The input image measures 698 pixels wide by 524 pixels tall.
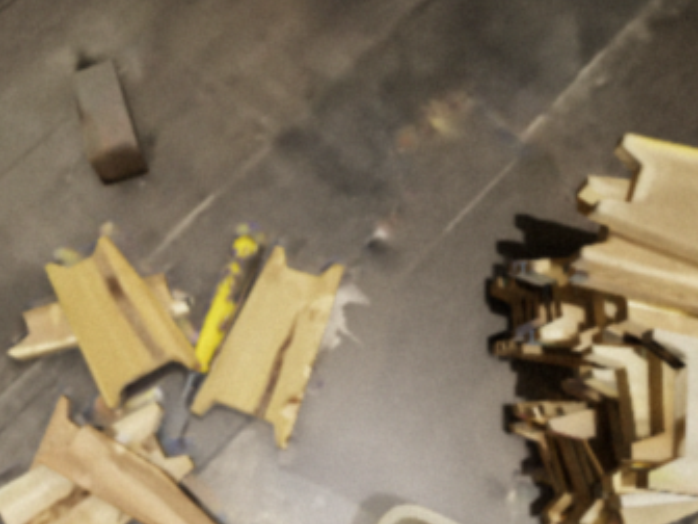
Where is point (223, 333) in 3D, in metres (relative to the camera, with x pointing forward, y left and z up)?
(0.395, 0.105, -0.059)

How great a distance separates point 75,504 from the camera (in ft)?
1.068

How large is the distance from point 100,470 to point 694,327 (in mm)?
372

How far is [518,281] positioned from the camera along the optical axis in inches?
16.00

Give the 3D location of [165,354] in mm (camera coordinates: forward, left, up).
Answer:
(379, 148, -74)

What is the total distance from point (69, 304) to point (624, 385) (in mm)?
385

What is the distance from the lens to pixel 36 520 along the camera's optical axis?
317 mm

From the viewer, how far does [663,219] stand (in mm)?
318

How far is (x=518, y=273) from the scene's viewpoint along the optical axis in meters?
0.395

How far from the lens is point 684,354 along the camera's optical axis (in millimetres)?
299

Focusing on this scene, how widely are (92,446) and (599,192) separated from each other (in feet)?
1.185

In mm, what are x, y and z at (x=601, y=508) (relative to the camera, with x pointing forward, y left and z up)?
(336, -147, -154)

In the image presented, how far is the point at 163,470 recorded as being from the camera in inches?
13.38

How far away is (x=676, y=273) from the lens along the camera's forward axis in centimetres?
31.5

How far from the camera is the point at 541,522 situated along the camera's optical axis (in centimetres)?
38.1

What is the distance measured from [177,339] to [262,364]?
0.229 ft
